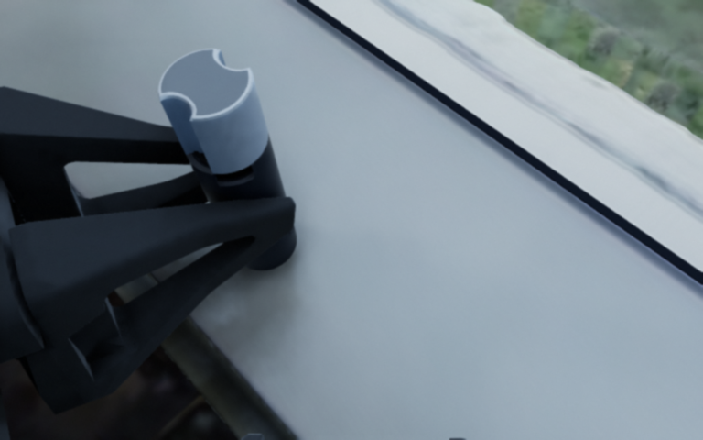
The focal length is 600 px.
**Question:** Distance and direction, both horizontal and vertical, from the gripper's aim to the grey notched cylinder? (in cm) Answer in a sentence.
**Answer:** Move 4.1 cm to the left and 4.7 cm up to align with the grey notched cylinder.

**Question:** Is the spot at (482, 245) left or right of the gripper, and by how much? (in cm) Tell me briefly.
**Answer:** About 4.3 cm to the right.

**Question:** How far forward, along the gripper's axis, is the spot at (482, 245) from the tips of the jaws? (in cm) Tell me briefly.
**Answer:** 11.8 cm forward.

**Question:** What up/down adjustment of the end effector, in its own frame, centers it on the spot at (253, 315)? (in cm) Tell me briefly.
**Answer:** The gripper should go 3.2 cm down.

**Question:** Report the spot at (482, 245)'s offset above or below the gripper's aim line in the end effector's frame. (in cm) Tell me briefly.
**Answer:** Go 1.5 cm down.

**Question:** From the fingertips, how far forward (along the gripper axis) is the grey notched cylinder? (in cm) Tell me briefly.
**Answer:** About 6.2 cm, forward only.

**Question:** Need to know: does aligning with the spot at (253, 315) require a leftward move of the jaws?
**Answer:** yes

